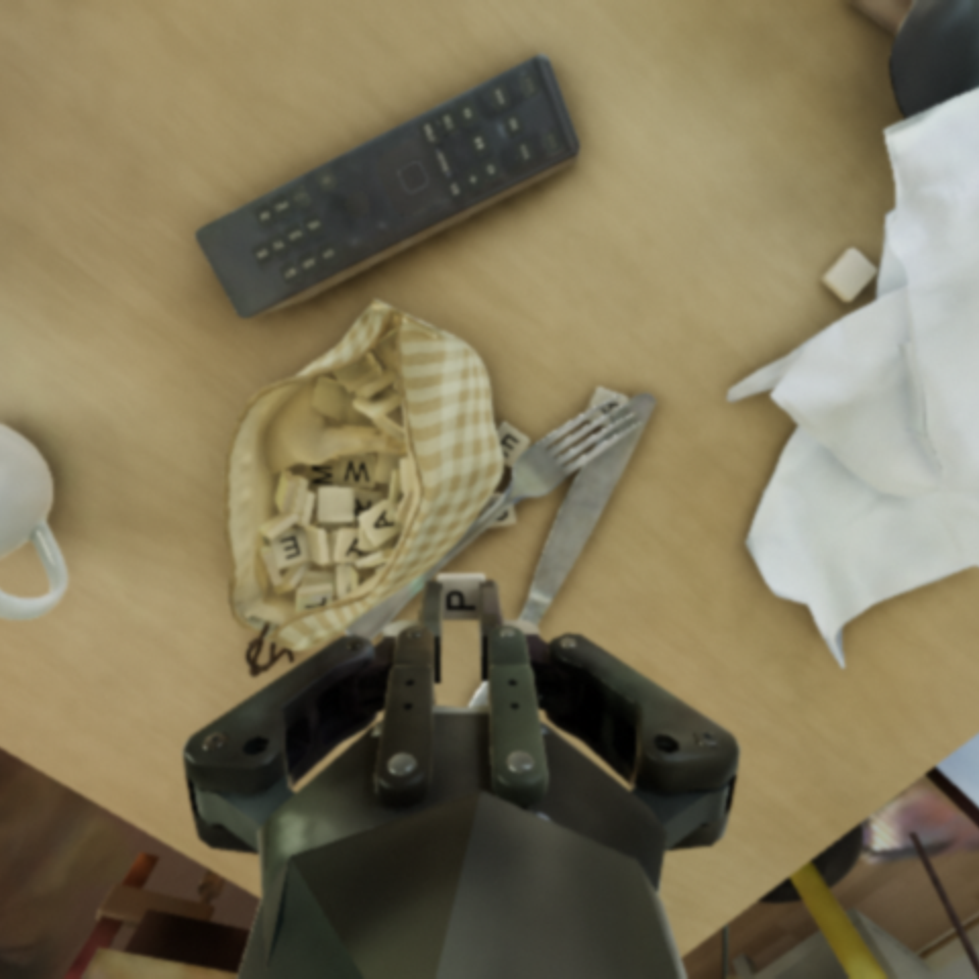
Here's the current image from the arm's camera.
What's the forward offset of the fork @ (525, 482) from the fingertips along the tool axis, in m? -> approx. 0.10 m
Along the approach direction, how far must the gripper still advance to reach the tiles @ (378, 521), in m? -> approx. 0.07 m
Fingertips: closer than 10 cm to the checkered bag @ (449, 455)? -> yes
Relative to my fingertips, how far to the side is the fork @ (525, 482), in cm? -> 4 cm right
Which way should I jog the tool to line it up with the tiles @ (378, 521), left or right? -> left
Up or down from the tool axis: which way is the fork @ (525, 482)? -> up
